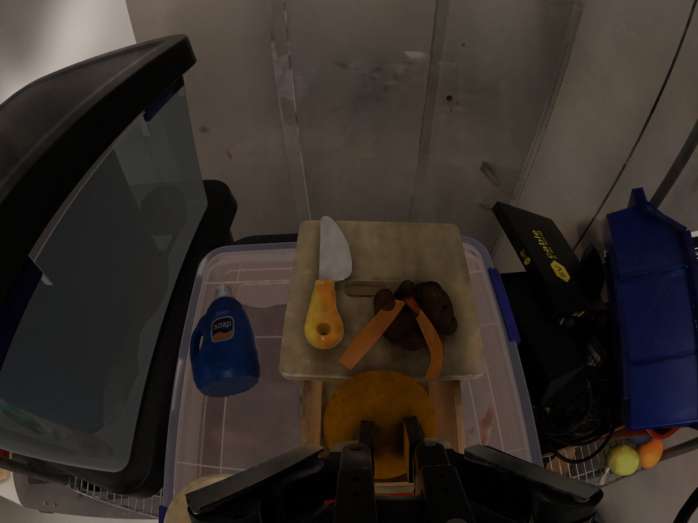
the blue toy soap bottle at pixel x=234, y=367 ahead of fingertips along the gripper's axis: 4.6 inches
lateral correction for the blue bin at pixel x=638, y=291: right
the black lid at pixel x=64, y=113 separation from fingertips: 15.2 inches
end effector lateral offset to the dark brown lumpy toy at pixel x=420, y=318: right 1.0 inches
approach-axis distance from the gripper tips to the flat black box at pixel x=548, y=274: 12.6 inches
